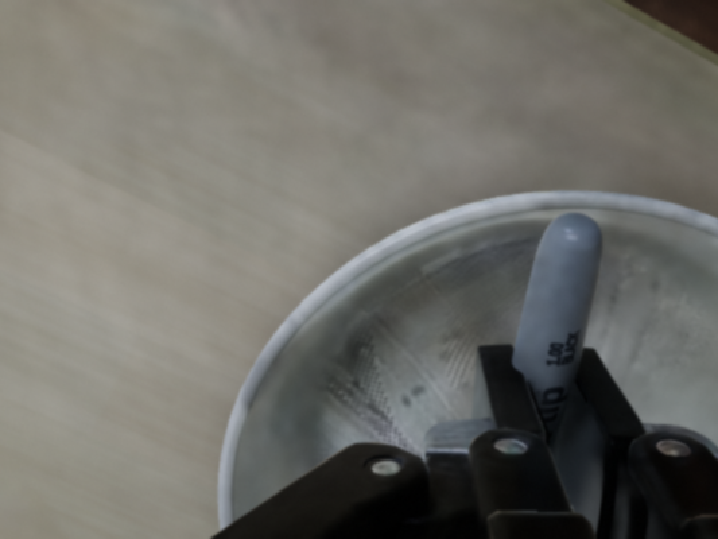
**Check whether the distance from the camera to the grey marker @ (554, 361) is below 8 cm.**
no

**Depth to the surface at (243, 134), please. In centimeters, please.**
21.3 cm

**What's the distance from my viewpoint to the surface at (210, 507) in centimeters?**
24.7 cm

